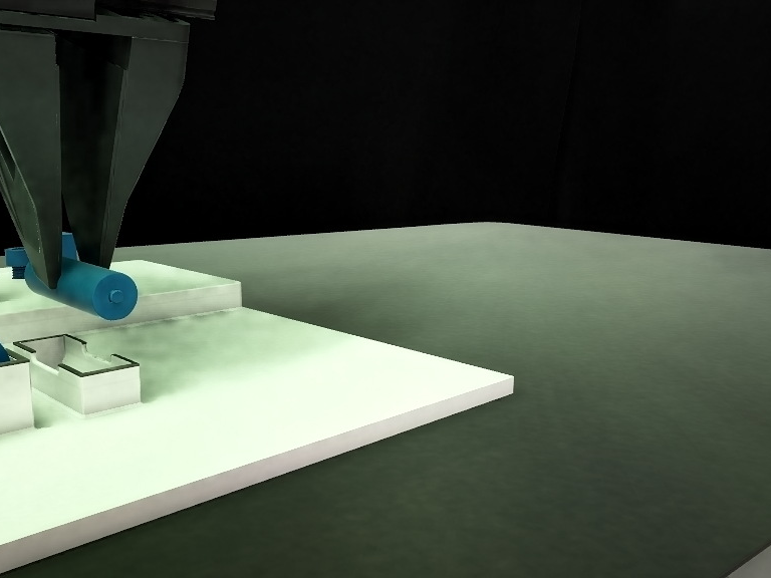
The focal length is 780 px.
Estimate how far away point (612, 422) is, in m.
0.250
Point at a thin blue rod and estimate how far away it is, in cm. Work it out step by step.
Position in the image: (115, 302)
Edges: (73, 308), (88, 263)
Size in the image = sqrt((88 - 73)^2 + (308 - 263)^2) = 47 px
Actual size: about 1.5 cm
Distance = focal length * actual size / size in the image = 780 * 1.5 / 47 = 24.9 cm
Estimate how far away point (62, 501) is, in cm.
17.6
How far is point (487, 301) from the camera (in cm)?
45.1
